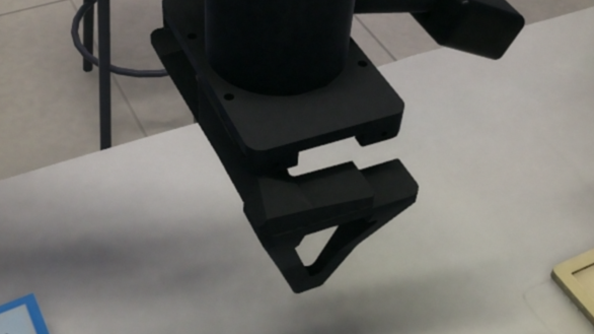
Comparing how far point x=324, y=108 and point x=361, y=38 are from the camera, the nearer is point x=324, y=108.
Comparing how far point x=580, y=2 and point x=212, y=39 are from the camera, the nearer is point x=212, y=39.
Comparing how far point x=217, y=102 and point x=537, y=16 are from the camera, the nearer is point x=217, y=102.
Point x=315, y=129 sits 29.8 centimetres from the camera.
